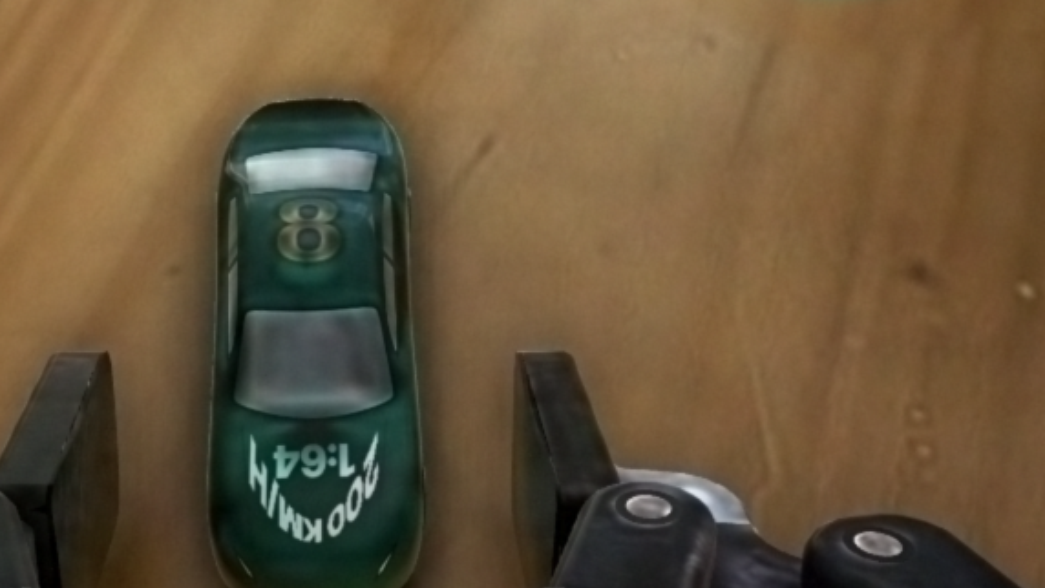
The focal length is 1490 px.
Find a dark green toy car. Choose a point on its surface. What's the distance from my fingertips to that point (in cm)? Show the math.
Where the fingertips would meet: at (310, 417), depth ≈ 18.1 cm
Dark green toy car: at (320, 311), depth ≈ 18.5 cm
Forward = object depth - fingertip depth = 18.5 - 18.1 = 0.4 cm
Right of the fingertips ≈ 0.1 cm
Down from the fingertips ≈ -1.3 cm
Total distance = √(forward² + right² + down²) = √(0.4² + 0.1² + (-1.3)²) = 1.4 cm
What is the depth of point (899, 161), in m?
0.220
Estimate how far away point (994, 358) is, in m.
0.202
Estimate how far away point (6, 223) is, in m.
0.217
